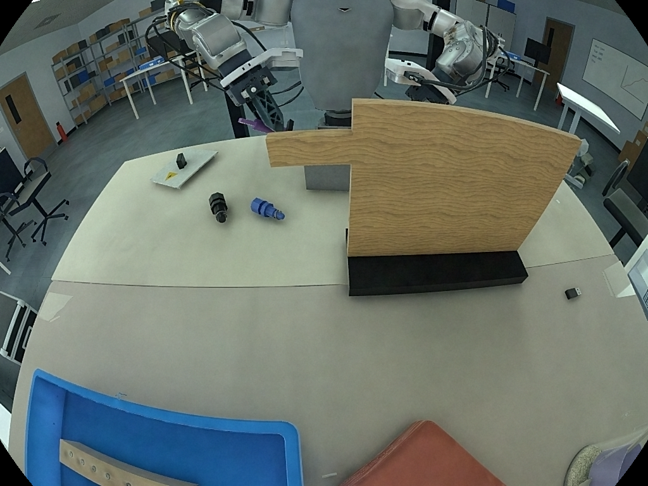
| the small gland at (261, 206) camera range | 15.0 inches |
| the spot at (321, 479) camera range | 6.8 inches |
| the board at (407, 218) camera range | 10.3 inches |
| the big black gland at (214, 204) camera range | 14.9 inches |
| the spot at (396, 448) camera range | 6.4 inches |
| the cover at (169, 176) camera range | 18.3 inches |
